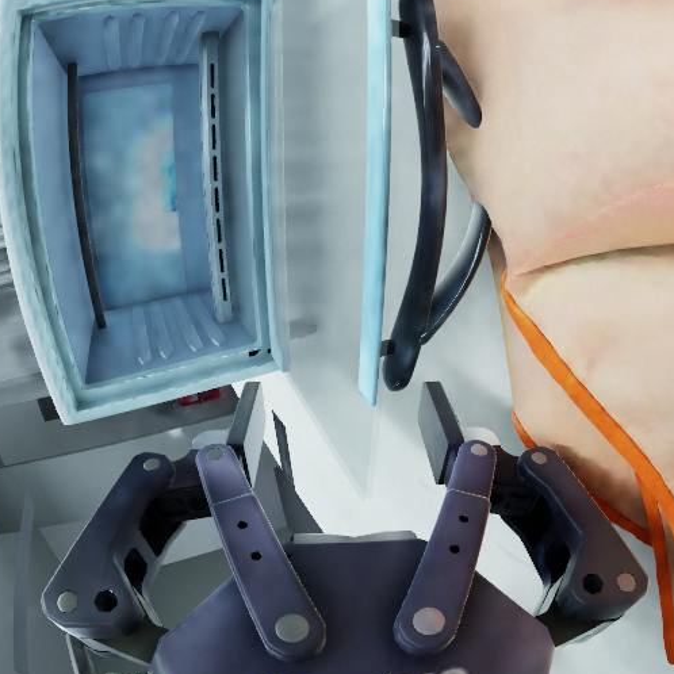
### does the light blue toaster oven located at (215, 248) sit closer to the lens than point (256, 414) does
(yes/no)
No

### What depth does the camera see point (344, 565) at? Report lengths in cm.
Roughly 7.2 centimetres

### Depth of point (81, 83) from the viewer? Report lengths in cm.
Roughly 23.4 centimetres

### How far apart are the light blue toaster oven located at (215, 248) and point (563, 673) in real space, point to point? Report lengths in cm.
Roughly 37.2 centimetres

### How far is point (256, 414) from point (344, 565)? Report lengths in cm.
Roughly 6.9 centimetres

